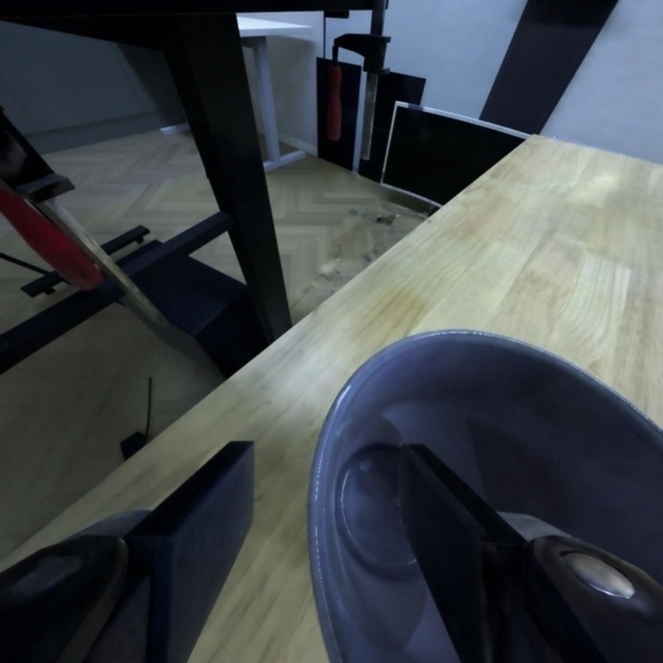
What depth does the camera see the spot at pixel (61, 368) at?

914 millimetres

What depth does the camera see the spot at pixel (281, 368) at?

202 millimetres

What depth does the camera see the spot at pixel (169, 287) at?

628 millimetres

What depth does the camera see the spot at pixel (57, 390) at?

864 millimetres

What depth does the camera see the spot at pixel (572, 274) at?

286 millimetres

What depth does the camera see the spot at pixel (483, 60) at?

1191 millimetres

